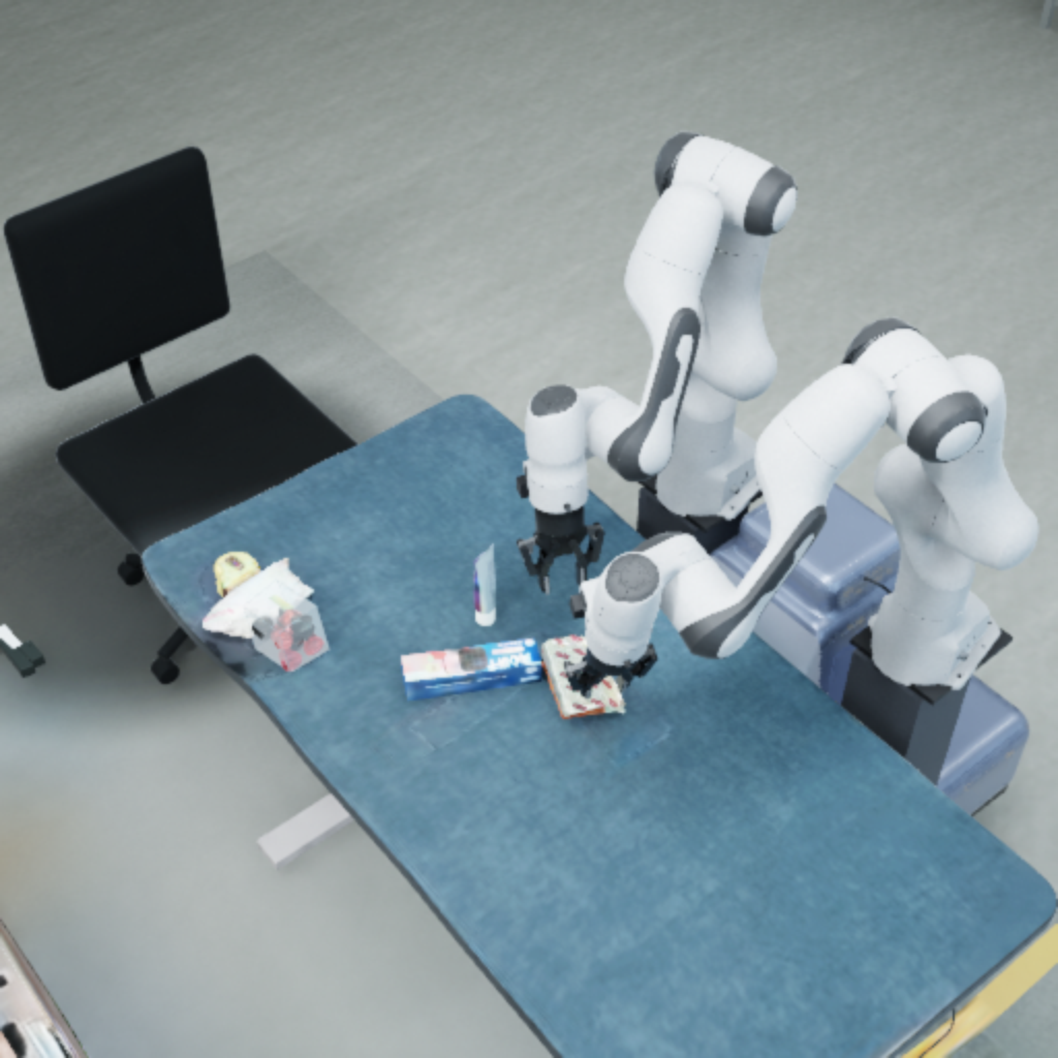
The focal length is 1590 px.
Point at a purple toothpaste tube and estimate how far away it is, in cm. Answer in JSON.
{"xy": [486, 571], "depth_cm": 253.1}
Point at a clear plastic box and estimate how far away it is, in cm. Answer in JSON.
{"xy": [271, 616], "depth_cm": 247.4}
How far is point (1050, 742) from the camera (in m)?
3.371
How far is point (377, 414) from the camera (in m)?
4.108
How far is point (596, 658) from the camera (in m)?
2.199
